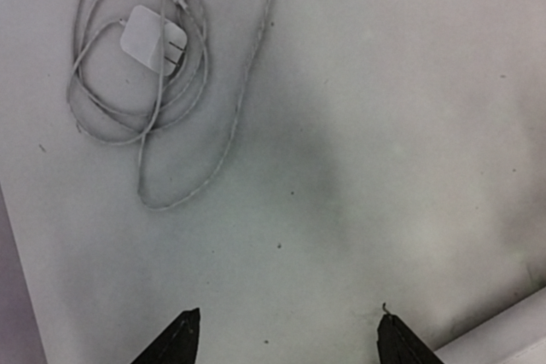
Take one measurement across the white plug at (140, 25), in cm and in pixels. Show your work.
Actual size: about 4.8 cm
Opposite edges: (140, 5), (140, 61)
Apparent size = 61 - 5 = 56 px
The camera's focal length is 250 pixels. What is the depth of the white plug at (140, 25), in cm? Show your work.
Depth = focal length * actual size / apparent size = 250 * 4.8 / 56 = 21.4 cm
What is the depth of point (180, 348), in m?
0.077
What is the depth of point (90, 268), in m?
0.285
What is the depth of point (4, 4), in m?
0.302
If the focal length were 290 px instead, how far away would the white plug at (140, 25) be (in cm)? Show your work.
Depth = focal length * actual size / apparent size = 290 * 4.8 / 56 = 24.9 cm
